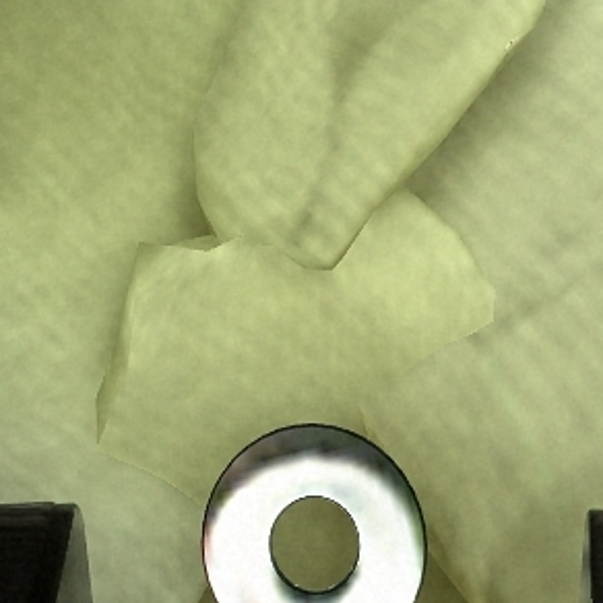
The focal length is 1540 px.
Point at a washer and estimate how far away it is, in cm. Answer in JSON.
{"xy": [323, 459], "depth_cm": 14.0}
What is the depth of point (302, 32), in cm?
15.5
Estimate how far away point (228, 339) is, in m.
0.154
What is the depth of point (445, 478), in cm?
14.9
